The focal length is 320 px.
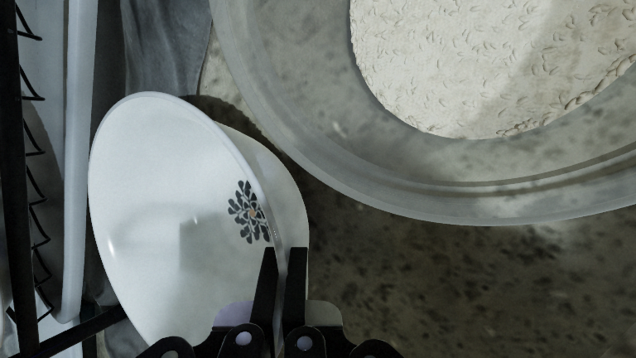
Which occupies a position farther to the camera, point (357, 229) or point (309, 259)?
point (309, 259)

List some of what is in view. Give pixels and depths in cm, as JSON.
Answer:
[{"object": "white rounded slab", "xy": [397, 88], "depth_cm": 13.6}]

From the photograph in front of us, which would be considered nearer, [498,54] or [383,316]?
[498,54]

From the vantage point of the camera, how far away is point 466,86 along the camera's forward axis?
0.398ft

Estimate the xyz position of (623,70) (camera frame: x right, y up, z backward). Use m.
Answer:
(0.096, 0.034, -0.099)

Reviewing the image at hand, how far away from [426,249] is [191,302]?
0.147 meters

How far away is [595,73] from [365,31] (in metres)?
0.084

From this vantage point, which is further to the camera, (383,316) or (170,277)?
(170,277)

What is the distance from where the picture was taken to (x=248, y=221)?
0.207 metres

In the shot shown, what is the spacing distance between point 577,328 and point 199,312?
193 mm

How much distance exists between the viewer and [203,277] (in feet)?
0.694

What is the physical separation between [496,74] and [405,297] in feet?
0.378

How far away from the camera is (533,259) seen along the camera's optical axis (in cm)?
13.4

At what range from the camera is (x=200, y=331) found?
0.606 feet

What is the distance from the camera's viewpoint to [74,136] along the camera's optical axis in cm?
20.8

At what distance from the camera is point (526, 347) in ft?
0.467

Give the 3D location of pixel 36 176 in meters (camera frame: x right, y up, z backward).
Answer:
(-0.268, 0.003, -0.301)

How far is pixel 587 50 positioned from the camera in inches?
4.06
